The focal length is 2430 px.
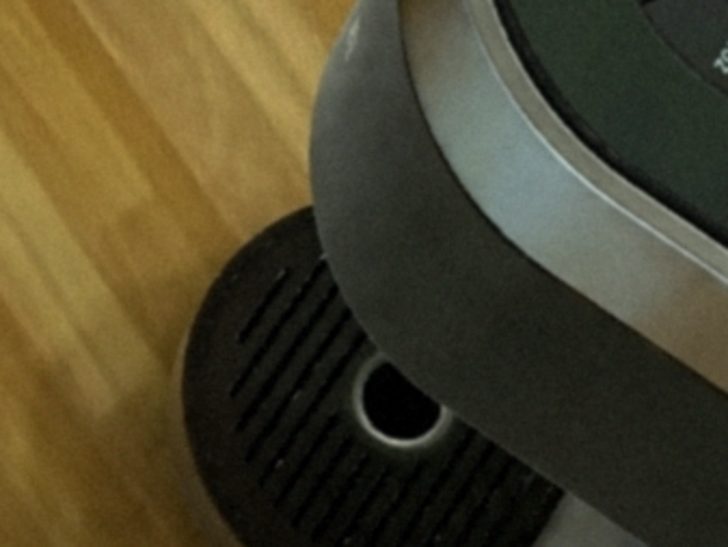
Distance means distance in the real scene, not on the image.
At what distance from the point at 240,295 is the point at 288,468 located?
49mm

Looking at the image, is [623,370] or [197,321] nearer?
[623,370]

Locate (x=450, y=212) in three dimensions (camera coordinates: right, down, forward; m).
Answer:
(0.015, -0.010, 0.411)

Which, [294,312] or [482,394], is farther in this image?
[294,312]

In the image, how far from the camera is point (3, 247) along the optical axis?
66.8 centimetres

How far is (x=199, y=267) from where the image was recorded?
0.68 m

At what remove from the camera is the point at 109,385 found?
0.66 m

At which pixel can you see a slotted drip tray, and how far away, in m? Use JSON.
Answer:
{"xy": [225, 359], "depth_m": 0.640}

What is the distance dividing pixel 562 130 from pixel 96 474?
0.31 m

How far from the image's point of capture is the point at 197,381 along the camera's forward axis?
63.8 cm

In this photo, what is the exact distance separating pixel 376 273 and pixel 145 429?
0.22m

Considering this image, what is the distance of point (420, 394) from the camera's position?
0.68m

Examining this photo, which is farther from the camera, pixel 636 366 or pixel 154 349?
pixel 154 349

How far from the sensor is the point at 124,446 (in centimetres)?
65.8

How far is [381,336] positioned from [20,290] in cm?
22.2

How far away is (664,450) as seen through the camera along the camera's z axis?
0.43 m

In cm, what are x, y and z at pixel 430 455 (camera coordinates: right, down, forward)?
(1.8, 4.8, 64.5)

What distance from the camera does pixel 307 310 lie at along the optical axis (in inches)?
25.59
